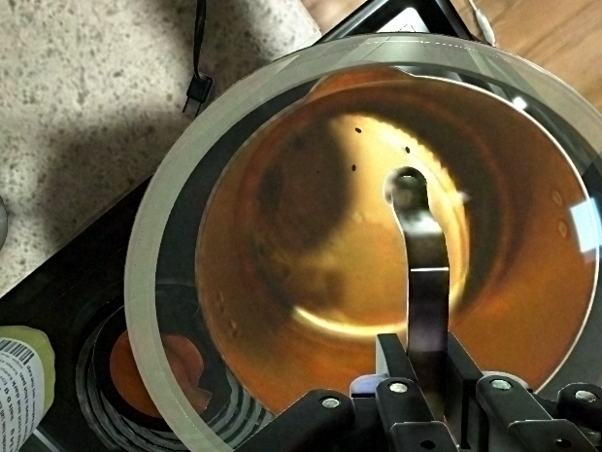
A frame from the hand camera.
camera-nearest of the spot at pixel (600, 449) and the spot at pixel (94, 143)	the spot at pixel (600, 449)
camera-nearest of the spot at pixel (63, 180) and the spot at pixel (493, 378)	the spot at pixel (493, 378)
sensor-to-black power cord at (204, 87) distance	41.1 cm
distance the black power cord at (204, 87) to the spot at pixel (600, 449)	38.1 cm
the spot at pixel (153, 130) distance from lens	43.5 cm
